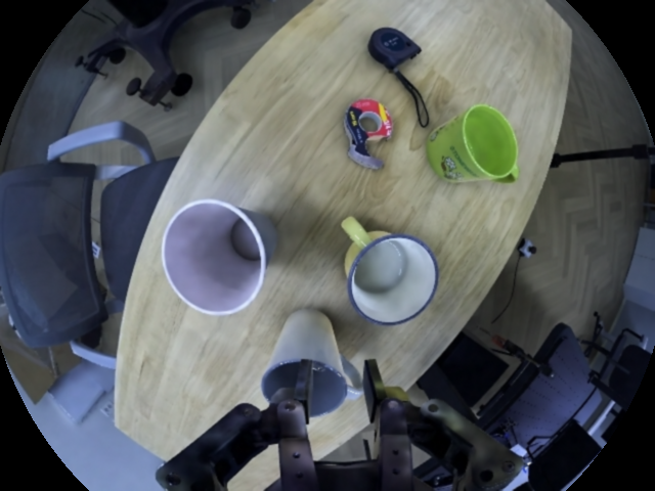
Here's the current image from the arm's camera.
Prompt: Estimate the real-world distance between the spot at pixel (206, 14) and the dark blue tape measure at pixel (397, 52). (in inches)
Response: Just about 55.2in.

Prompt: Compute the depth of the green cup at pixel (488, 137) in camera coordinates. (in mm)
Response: Approximately 236mm.

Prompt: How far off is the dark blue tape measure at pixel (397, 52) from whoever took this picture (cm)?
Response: It's 22.8cm away.

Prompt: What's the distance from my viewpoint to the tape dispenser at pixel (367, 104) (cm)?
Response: 25.5cm, roughly.

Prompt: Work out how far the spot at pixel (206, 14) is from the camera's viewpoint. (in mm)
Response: About 740mm from the camera.

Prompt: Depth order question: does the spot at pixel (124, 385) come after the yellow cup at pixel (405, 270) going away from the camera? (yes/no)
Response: Yes.

